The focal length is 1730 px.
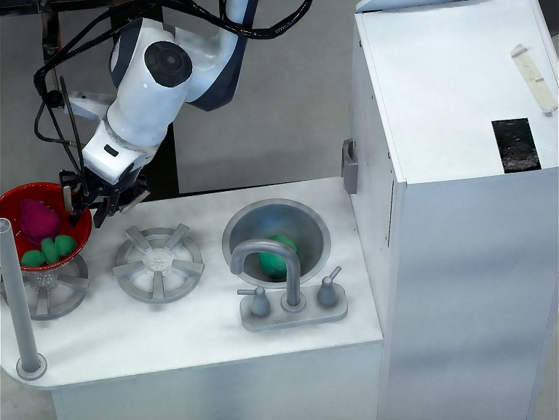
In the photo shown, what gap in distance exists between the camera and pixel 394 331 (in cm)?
251.4

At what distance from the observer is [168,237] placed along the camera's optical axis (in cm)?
262.0

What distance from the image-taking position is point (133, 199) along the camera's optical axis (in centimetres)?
253.7

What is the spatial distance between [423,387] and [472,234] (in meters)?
0.41

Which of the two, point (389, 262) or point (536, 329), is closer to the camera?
point (389, 262)

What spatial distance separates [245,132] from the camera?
129.81 inches

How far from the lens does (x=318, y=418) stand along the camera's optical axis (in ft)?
8.85

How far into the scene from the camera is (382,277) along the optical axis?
2.46 meters

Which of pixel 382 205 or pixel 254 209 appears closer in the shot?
pixel 382 205

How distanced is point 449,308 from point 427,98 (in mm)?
347

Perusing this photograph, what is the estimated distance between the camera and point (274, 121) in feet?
10.87

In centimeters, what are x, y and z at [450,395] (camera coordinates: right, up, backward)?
(26.5, -28.8, -269.6)

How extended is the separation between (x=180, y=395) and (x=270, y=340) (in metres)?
0.17

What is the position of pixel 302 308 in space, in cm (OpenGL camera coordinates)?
(3.3, -14.4, -252.7)

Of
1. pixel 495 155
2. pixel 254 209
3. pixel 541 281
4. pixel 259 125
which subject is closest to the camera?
pixel 495 155

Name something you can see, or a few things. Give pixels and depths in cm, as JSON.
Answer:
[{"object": "grey tap faucet", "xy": [272, 246], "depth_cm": 242.0}, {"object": "pink beet toy", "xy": [46, 234], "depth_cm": 255.6}, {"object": "toy tap knob", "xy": [330, 297], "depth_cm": 252.1}]

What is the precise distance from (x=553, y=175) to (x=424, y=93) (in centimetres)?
20.2

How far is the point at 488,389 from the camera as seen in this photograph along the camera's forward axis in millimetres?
2695
